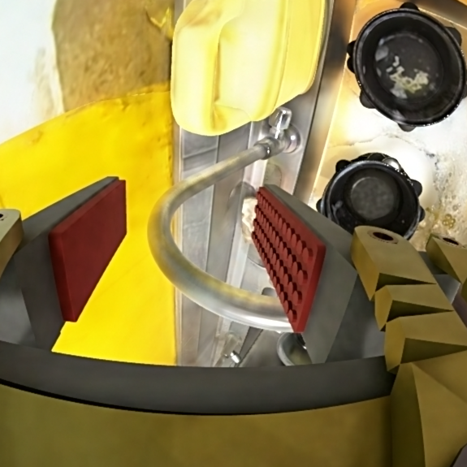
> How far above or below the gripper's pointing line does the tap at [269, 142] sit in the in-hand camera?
up by 15 mm
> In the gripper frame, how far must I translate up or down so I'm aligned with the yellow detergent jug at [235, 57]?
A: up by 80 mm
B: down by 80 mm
A
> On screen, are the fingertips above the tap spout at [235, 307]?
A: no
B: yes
B
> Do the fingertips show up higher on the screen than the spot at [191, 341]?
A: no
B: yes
B
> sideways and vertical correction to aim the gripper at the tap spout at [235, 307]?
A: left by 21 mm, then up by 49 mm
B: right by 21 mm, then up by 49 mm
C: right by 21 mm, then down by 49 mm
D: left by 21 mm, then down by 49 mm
C
